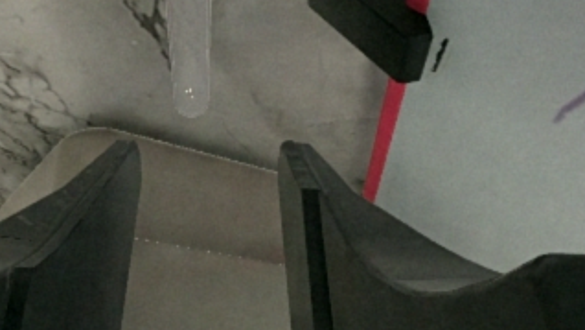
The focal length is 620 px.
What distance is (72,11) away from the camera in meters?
0.165

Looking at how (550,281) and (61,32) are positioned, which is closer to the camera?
(550,281)

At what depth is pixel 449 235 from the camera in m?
0.208

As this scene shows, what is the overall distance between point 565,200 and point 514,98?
31 mm

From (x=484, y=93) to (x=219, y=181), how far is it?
0.392 ft

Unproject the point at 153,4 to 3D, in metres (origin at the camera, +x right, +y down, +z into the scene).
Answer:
(-0.038, -0.044, 0.166)

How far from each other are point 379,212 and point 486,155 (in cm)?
6.6

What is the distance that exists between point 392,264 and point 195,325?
0.133 m

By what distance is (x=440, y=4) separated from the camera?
0.130 metres

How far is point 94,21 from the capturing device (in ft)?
0.556

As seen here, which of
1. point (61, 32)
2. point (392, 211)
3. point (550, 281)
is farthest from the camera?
point (392, 211)

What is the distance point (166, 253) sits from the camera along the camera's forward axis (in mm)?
205

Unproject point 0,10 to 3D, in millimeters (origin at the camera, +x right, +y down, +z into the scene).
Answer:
(-81, -43, 161)

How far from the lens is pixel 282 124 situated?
233mm

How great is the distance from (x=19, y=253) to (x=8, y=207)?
197 millimetres

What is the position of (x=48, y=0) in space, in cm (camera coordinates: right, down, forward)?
(-6.6, -4.4, 16.0)

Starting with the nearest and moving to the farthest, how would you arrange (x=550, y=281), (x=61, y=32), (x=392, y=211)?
(x=550, y=281), (x=61, y=32), (x=392, y=211)

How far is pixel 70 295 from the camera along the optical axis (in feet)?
0.292

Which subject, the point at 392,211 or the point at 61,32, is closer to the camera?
the point at 61,32

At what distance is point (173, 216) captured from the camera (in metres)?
0.216

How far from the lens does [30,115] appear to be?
0.696 ft

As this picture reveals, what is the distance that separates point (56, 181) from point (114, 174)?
0.102 meters
